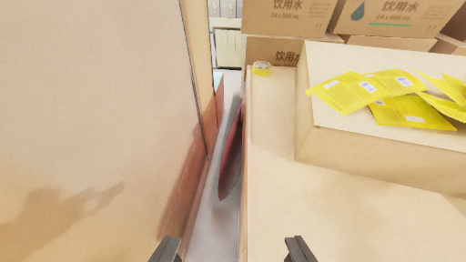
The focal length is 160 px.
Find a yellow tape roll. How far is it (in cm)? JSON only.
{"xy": [261, 68], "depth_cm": 95.2}
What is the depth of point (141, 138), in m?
0.43
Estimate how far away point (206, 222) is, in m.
1.01
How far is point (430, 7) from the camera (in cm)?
82.2
